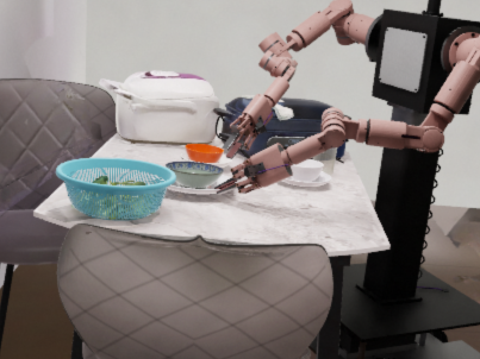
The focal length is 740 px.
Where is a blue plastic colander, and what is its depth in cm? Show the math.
Location: (136, 190)
Endpoints: (66, 189), (166, 189)
Size in pixels = 166 - 66 = 100 px
Real size ≈ 21.7 cm
Distance from the camera = focal length * real size / size in pixels = 740 * 21.7 / 100 = 160.6 cm
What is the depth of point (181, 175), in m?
1.908
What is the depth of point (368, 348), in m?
2.467
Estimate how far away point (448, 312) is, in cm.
249.1
